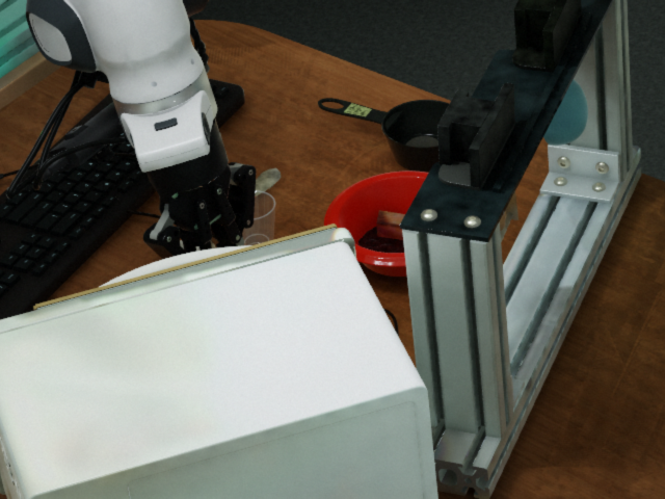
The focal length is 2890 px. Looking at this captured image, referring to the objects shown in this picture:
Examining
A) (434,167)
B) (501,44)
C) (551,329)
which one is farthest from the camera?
(501,44)

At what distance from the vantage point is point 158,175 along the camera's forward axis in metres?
2.623

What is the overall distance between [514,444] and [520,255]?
0.233 m

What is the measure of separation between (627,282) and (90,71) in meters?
0.562

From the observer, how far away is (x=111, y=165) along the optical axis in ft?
9.731

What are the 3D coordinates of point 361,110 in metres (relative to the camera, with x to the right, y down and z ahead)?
(0.029, -0.143, 2.975)

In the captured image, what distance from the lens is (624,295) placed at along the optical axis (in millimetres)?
2757

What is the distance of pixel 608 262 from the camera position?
9.182 ft

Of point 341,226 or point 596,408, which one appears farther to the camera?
point 341,226

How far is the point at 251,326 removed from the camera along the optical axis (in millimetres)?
2456

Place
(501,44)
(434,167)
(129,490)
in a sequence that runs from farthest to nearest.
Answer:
(501,44) > (434,167) > (129,490)

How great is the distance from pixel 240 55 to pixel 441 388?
69.6 centimetres

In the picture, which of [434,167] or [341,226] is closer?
[434,167]

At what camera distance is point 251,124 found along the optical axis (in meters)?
3.036

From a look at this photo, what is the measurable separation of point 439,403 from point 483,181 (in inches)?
8.73

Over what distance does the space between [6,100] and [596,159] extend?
0.721 metres

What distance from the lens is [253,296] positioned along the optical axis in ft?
8.163

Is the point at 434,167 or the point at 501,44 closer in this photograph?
the point at 434,167

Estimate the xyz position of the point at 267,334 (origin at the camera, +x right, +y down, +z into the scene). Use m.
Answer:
(-0.055, 0.072, 2.446)

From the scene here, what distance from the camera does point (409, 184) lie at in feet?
9.379

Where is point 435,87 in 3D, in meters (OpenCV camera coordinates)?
(0.157, -0.245, 4.380)

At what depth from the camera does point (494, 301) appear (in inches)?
97.18

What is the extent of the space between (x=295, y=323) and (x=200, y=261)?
127 millimetres
